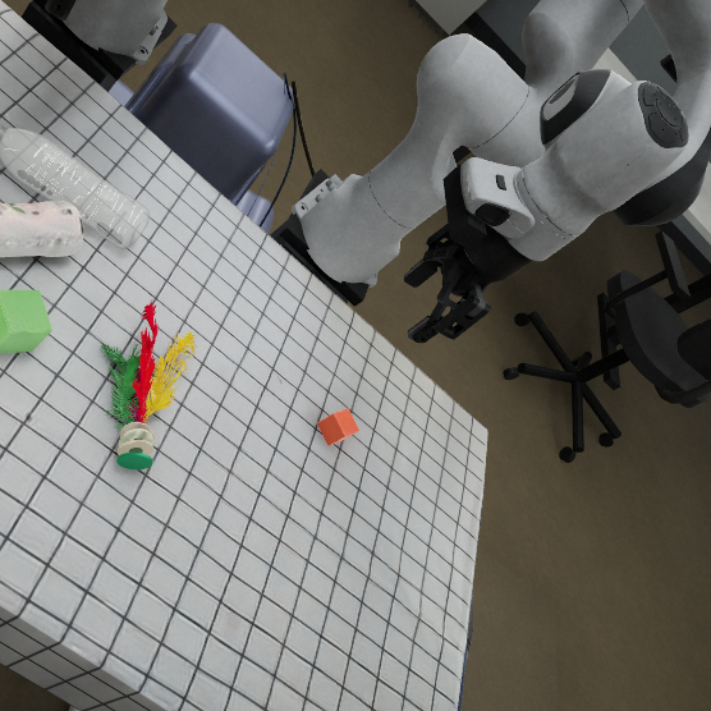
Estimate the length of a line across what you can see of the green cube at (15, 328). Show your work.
Real size ≈ 6.8 cm
Edges: (14, 290), (17, 352)
Apparent size = √((17 − 14)² + (352 − 290)²) = 62 px
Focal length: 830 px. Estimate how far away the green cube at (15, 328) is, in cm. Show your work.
Distance from the camera = focal length × real size / apparent size = 830 × 6.8 / 62 = 91.0 cm
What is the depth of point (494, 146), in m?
1.11
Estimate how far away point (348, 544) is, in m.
1.07
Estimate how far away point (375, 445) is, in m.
1.20
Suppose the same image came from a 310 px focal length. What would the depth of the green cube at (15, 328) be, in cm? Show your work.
Distance from the camera = focal length × real size / apparent size = 310 × 6.8 / 62 = 34.0 cm
